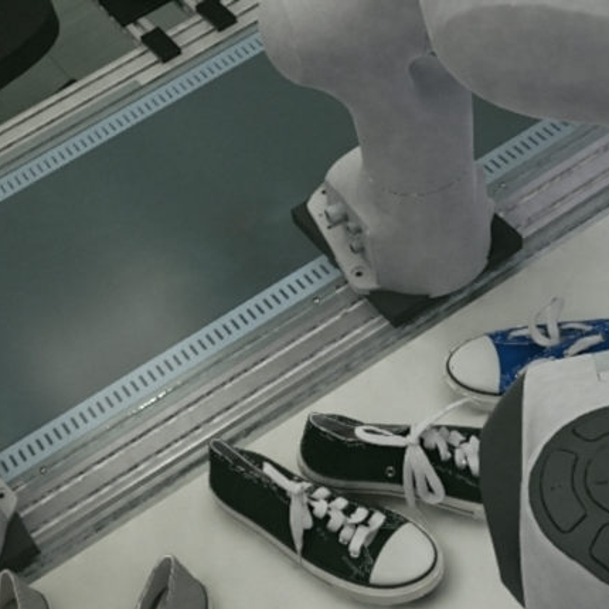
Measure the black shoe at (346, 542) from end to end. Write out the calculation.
True size ≈ 24.5 cm
Edge pixels: (208, 485), (438, 581)
Size in pixels = √((438 − 208)² + (581 − 485)²) = 249 px
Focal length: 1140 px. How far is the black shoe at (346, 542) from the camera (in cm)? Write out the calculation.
Distance from the camera = focal length × true size ÷ size in pixels = 1140 × 24.5 ÷ 249 = 112.2 cm
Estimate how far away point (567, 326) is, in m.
1.111
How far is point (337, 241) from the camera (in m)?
1.270
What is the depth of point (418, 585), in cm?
102.1
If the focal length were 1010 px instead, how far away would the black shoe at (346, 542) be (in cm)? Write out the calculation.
Distance from the camera = focal length × true size ÷ size in pixels = 1010 × 24.5 ÷ 249 = 99.4 cm
